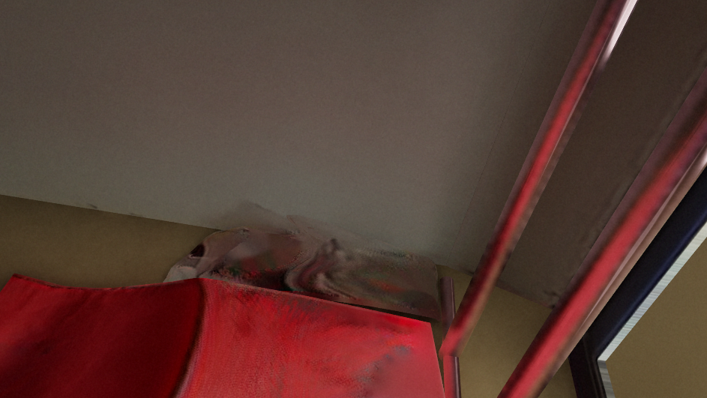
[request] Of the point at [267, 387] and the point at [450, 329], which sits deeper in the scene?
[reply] the point at [450, 329]
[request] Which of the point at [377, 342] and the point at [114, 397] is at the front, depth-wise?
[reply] the point at [114, 397]
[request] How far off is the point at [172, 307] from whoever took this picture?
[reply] roughly 0.525m
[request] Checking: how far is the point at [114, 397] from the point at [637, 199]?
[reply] roughly 0.404m
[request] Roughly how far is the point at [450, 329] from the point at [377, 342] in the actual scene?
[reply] roughly 0.073m
